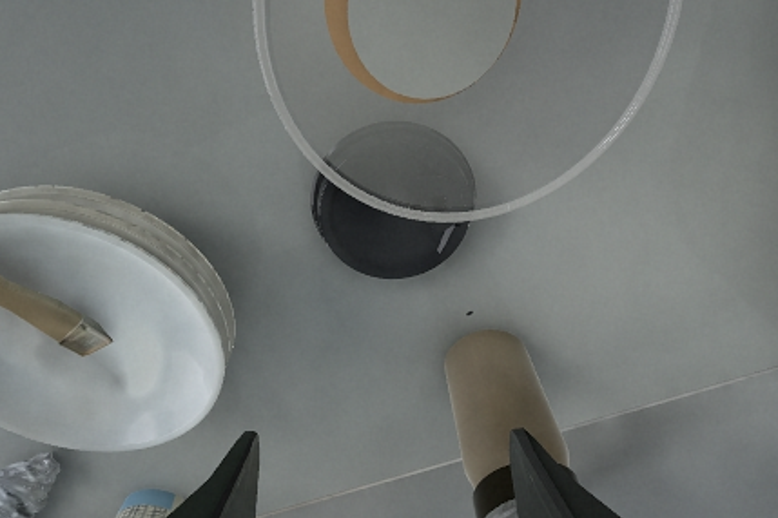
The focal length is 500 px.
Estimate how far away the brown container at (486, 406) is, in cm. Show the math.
Physical size ~ 5.4 cm
Opposite edges: (453, 414), (545, 393)
Size in the image = sqrt((545 - 453)**2 + (414 - 393)**2) = 94 px
Distance from the camera = focal length * physical size / size in the image = 500 * 5.4 / 94 = 28.7 cm
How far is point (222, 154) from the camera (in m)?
0.261
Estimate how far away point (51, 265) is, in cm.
25.6
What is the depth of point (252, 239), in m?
0.288
